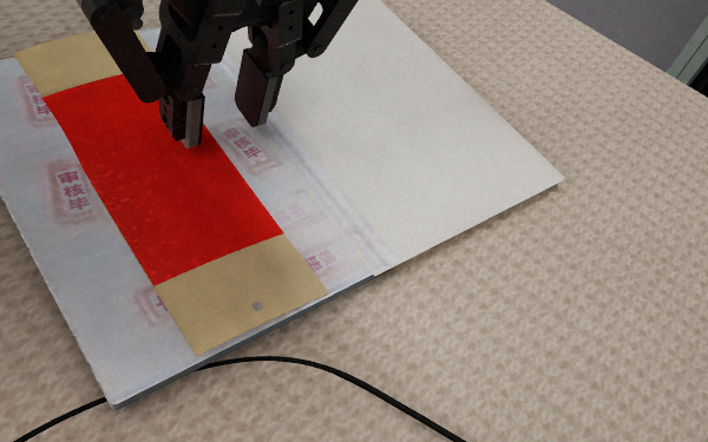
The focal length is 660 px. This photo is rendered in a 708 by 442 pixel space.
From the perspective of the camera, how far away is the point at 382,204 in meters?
0.357

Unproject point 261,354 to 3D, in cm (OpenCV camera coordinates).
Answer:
(-4.1, 6.0, 29.7)

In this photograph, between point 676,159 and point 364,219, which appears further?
point 676,159

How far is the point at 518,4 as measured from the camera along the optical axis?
53.7cm

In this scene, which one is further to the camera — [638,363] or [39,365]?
[638,363]

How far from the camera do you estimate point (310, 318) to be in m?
0.313

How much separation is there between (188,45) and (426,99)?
18.7 cm

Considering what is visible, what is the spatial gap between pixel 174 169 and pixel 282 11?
10.7cm

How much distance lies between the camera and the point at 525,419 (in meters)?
0.304

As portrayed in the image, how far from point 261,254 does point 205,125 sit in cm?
9.1

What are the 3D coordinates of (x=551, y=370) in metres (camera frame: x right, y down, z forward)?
(0.097, 0.073, 0.323)

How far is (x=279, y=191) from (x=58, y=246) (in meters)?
0.108

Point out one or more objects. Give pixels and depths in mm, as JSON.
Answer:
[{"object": "red paper strip", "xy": [196, 191], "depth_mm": 334}, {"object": "notebook", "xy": [387, 156], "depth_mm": 382}, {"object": "black cable", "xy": [421, 417], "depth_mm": 289}]

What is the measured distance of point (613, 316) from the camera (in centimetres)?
35.2

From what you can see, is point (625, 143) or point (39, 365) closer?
point (39, 365)

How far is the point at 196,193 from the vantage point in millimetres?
333

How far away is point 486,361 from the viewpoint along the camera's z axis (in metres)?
0.319

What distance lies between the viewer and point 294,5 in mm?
279
